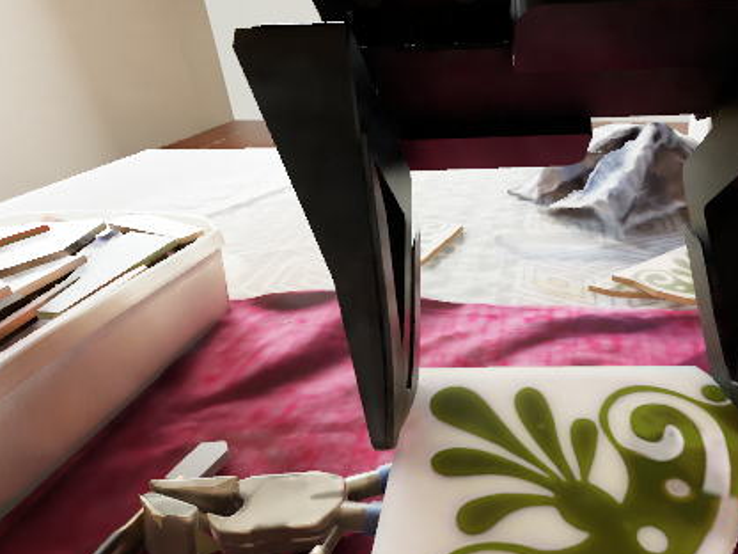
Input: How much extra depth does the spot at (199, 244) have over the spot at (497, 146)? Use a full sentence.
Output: Compared with the spot at (497, 146), the spot at (199, 244) is farther from the lens by 174 mm.
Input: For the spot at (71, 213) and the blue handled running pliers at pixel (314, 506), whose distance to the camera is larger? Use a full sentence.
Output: Checking the spot at (71, 213) against the blue handled running pliers at pixel (314, 506), the farther from the camera turns out to be the spot at (71, 213).
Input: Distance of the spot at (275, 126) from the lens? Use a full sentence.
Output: The camera is separated from the spot at (275, 126) by 101 mm.
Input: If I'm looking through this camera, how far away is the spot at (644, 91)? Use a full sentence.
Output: In camera coordinates, the spot at (644, 91) has a depth of 114 mm.
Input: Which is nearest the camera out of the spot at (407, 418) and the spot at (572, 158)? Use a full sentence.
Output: Of the spot at (572, 158) and the spot at (407, 418), the one nearer the lens is the spot at (407, 418).
